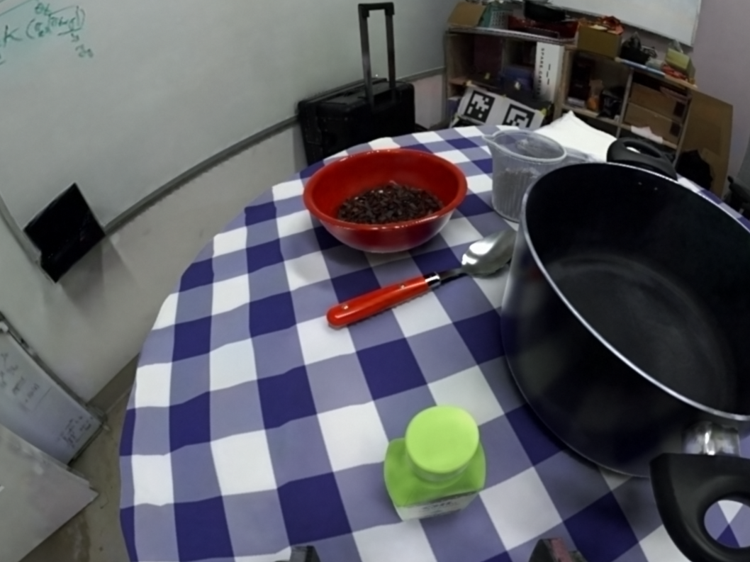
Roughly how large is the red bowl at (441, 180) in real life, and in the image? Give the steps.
Actual span ≈ 14.8 cm
Edge pixels: (303, 200), (462, 200)
Apparent span = 462 − 303 = 159 px
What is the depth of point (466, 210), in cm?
39.3
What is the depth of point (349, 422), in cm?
22.9
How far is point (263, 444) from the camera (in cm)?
21.7
